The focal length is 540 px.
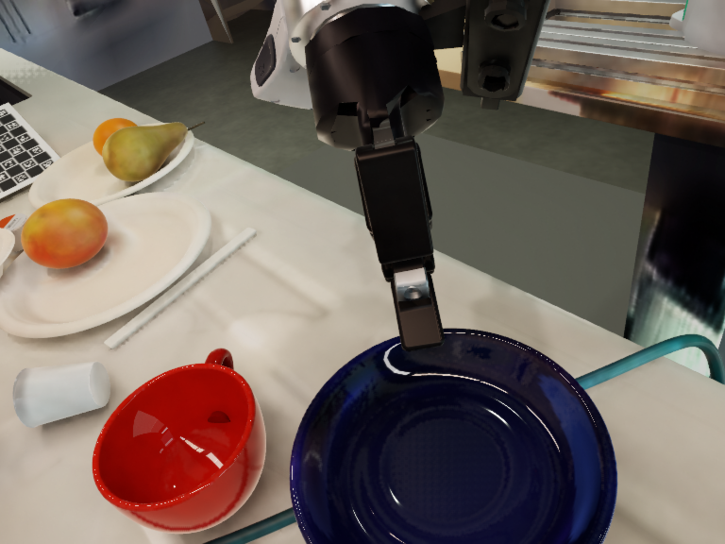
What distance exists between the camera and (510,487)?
231 millimetres

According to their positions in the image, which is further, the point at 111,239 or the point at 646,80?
the point at 111,239

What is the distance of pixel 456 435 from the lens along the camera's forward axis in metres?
0.256

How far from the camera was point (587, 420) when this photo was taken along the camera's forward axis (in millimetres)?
231

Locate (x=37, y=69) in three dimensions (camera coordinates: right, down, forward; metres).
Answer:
(-0.801, -0.499, 1.313)

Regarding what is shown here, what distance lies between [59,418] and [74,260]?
20.2 centimetres

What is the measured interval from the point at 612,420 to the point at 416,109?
211 mm

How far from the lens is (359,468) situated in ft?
0.827

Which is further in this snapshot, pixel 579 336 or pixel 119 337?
pixel 119 337

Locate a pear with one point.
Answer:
(140, 161)

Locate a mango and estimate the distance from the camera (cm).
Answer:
(49, 241), 52.2 cm

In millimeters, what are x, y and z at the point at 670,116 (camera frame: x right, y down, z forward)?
(291, -147, 522)

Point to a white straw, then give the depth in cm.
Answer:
[238, 241], 53.3 cm

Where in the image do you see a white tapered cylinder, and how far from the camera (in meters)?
[54,399], 0.379 meters

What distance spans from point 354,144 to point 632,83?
1.229 ft

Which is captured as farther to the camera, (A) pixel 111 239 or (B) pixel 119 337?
(A) pixel 111 239

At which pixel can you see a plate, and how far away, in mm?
[164, 233], 581 mm

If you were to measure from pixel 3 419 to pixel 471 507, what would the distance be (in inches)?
14.81

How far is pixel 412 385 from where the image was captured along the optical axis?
0.920 feet

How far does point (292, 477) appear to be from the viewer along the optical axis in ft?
0.775

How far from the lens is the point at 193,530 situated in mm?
283

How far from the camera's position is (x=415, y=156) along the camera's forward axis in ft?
0.786
